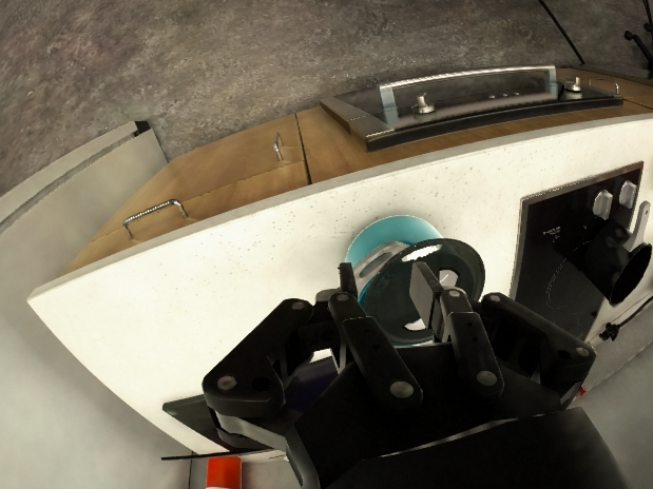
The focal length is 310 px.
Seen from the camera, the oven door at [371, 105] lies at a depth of 22 inches.
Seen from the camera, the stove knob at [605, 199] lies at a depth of 12 inches.
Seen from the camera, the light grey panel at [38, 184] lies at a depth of 16 inches.
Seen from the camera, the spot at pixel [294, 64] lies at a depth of 37 inches.
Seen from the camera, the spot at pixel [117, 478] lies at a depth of 15 inches.
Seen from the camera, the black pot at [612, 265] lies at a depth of 12 inches.
